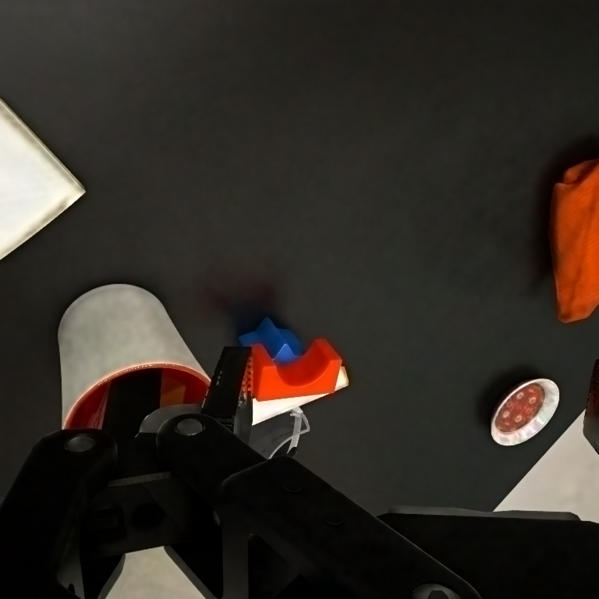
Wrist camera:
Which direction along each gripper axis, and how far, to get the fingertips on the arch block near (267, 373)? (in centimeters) 5.6 centimeters to the left, 11.5 centimeters down, 22.5 centimeters forward
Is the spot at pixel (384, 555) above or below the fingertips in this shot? below
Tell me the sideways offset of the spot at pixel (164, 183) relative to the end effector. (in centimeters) 12.1 centimeters to the left
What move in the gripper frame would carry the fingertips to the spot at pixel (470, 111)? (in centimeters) 9.0 centimeters to the right, 4.7 centimeters up, 33.7 centimeters forward
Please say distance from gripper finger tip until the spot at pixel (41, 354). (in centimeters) about 32.9 centimeters
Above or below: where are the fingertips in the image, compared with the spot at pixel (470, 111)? below
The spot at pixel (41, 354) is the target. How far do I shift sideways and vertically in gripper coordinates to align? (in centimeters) 20.9 centimeters to the left, 10.5 centimeters down
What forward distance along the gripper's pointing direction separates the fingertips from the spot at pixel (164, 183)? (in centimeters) about 24.8 centimeters
